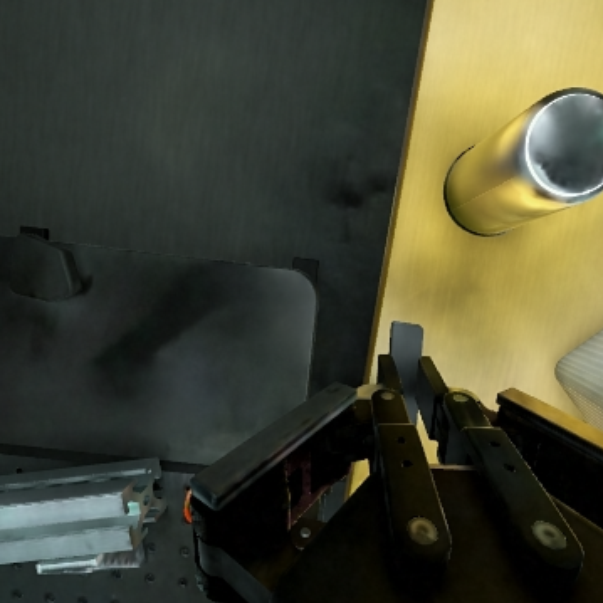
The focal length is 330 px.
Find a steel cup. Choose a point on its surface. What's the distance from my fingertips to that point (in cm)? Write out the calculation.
Where the fingertips would meet: at (404, 374), depth ≈ 16.9 cm
Steel cup: at (529, 148), depth ≈ 14.6 cm
Forward = object depth − fingertip depth = 14.6 − 16.9 = -2.3 cm
Right of the fingertips ≈ 5.2 cm
Down from the fingertips ≈ -10.4 cm
Straight-line distance = √(forward² + right² + down²) = √((-2.3)² + 5.2² + (-10.4)²) = 11.9 cm
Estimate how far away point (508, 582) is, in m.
0.064
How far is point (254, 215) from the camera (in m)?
0.961
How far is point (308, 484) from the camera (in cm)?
10.3
